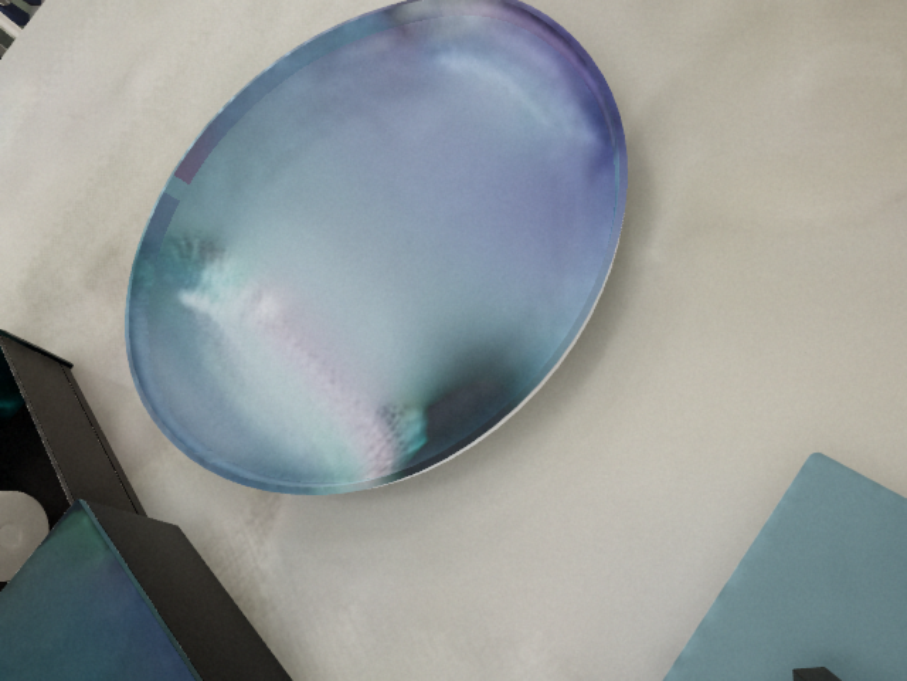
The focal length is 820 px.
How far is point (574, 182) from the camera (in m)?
0.34
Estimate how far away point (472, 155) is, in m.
0.38
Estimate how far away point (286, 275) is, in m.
0.40
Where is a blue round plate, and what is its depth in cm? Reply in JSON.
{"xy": [313, 241], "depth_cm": 40.6}
